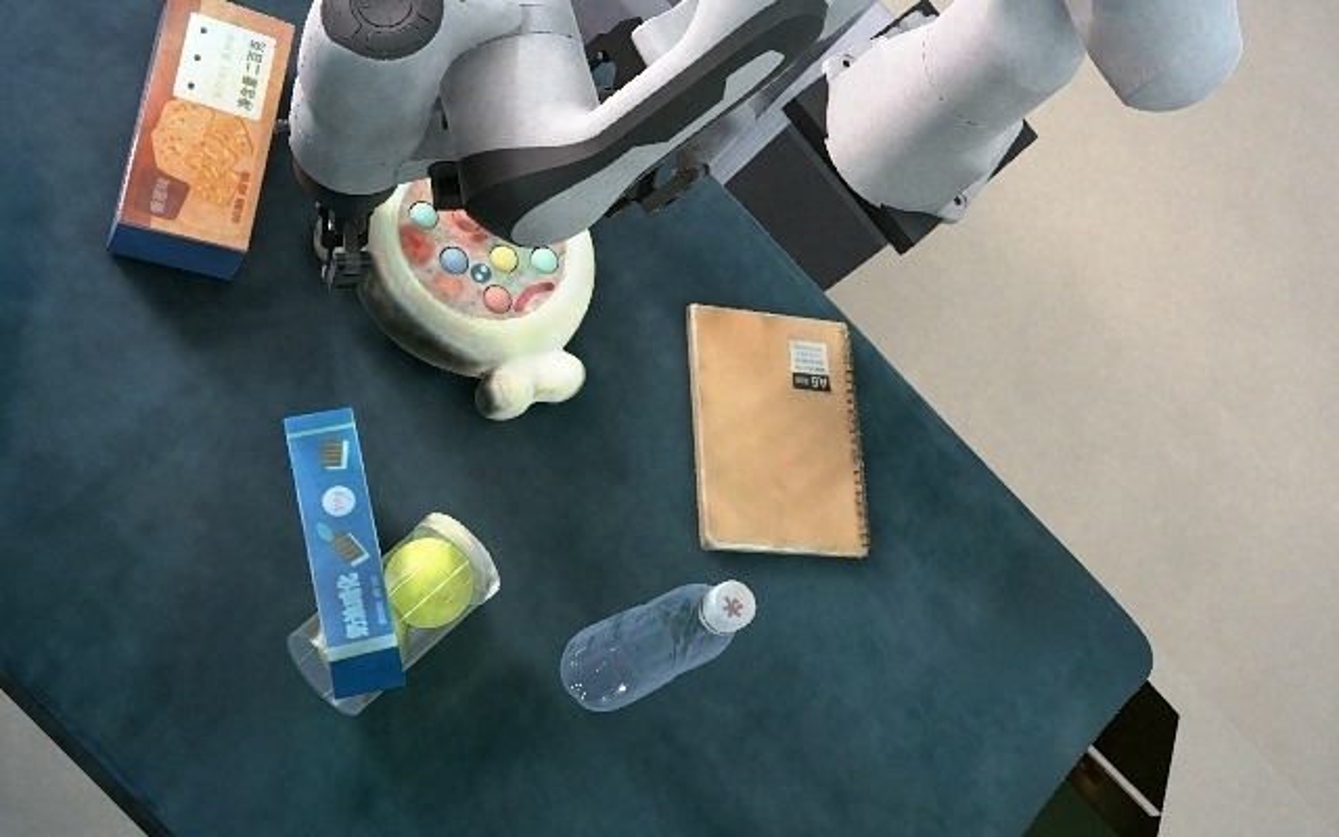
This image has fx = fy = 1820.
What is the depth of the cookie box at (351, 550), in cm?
121.3
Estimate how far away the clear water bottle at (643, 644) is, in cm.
129.7
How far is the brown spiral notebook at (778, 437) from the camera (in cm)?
158.5
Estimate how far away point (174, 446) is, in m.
1.296
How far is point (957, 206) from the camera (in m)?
1.648
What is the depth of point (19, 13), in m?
1.348
